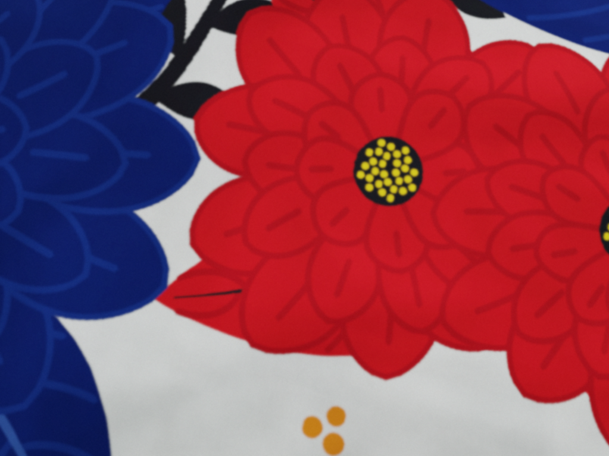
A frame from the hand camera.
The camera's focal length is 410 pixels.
From where this photo was taken, how far away is the spot at (480, 327) (cm)? Tell me briefly.
Around 18.3cm.
Need depth of the spot at (152, 383) from the camera. I need it in cm. Tell me briefly.
The spot at (152, 383) sits about 17.3cm away.
Tell me how far into the scene the spot at (572, 82) sits, measured from the camera. I need it in cm. Tell me briefly.
Maybe 19.8cm.
How far is the spot at (74, 43) from me, looking through this camera (cm)? Tell me briefly.
About 18.9cm from the camera.
How far does the spot at (379, 333) lie from the point of view of this shot (cm)? Tell me briefly.
I'd estimate 18.0cm.
distance camera the spot at (16, 210)
I need it in cm. Tell me briefly.
The depth is 17.8cm.
